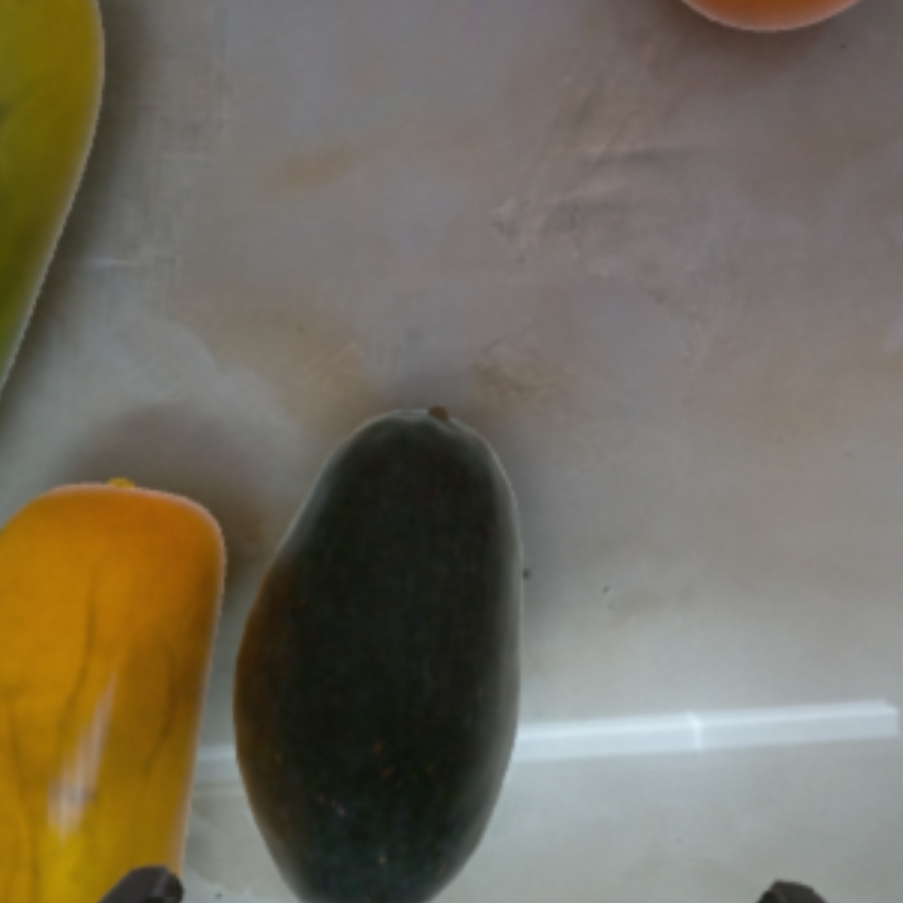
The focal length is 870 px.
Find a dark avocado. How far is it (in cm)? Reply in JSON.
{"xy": [393, 698], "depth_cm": 13.2}
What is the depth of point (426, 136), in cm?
17.3
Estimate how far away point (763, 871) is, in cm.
18.0
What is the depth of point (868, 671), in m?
0.177
